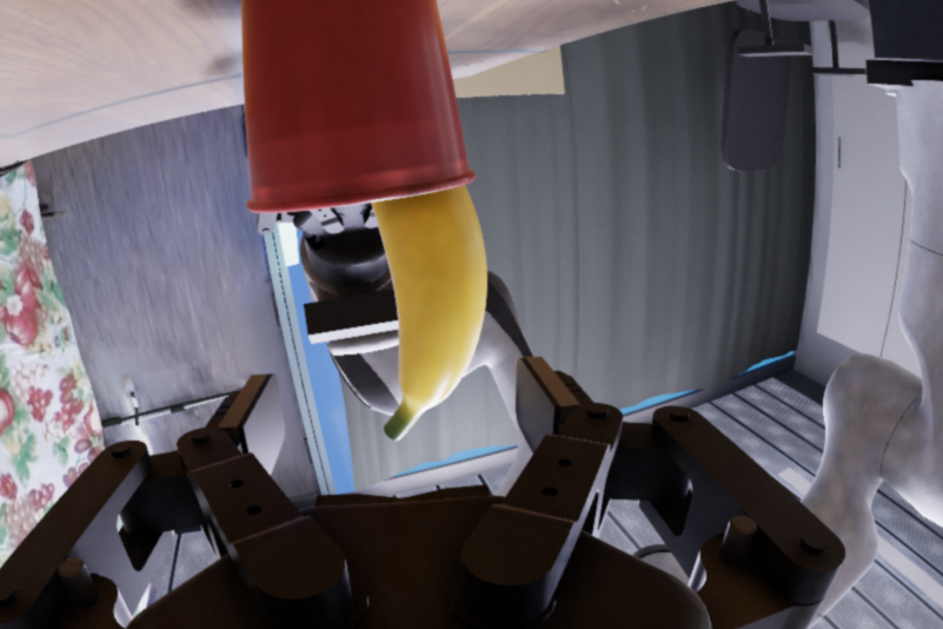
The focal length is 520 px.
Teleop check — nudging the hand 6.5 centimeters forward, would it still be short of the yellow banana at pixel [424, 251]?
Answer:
No
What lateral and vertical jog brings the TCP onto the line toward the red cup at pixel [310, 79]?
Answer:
Left by 2.7 centimeters; up by 9.6 centimeters
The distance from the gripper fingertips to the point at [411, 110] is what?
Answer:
About 9.1 centimeters
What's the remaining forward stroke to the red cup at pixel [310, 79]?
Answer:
About 2.4 centimeters
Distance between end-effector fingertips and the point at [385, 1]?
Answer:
About 12.7 centimeters
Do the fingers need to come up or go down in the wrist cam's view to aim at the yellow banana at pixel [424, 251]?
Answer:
Up
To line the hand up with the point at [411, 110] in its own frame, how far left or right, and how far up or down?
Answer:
Right by 0.5 centimeters; up by 8.6 centimeters
